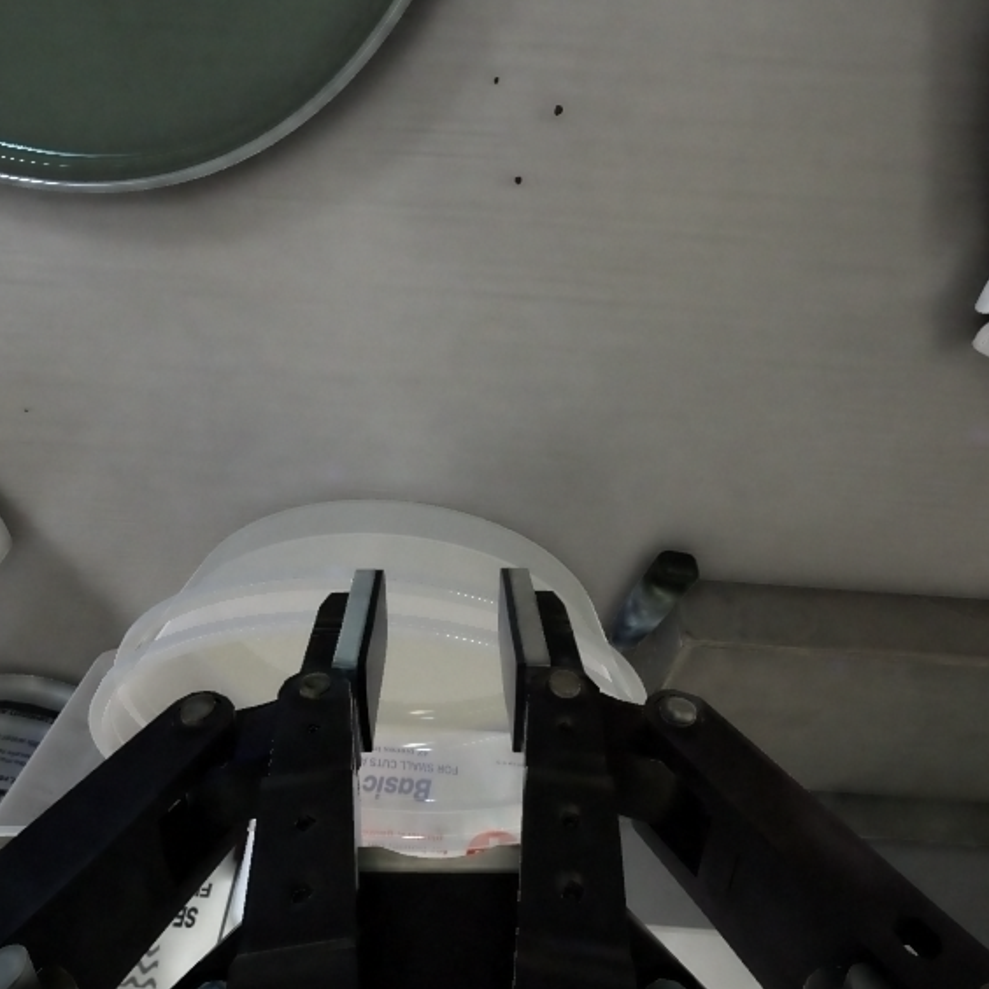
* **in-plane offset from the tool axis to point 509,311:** right 0.8 inches; up 2.2 inches
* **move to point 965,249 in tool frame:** right 6.2 inches; up 3.0 inches; forward 3.0 inches
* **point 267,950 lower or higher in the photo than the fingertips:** lower
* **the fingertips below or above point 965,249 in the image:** below
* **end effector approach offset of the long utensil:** 5.0 inches
